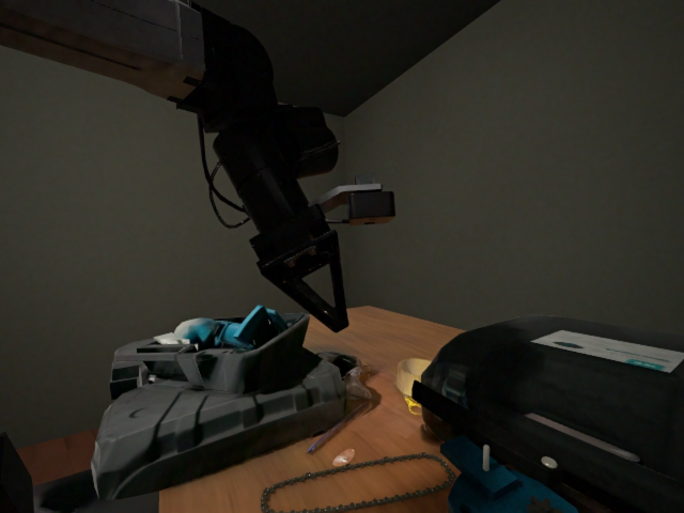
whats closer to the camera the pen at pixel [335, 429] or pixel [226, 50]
Going with pixel [226, 50].
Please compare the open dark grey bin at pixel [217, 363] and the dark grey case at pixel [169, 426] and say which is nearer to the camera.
the dark grey case
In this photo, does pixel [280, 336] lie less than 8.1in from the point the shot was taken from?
no
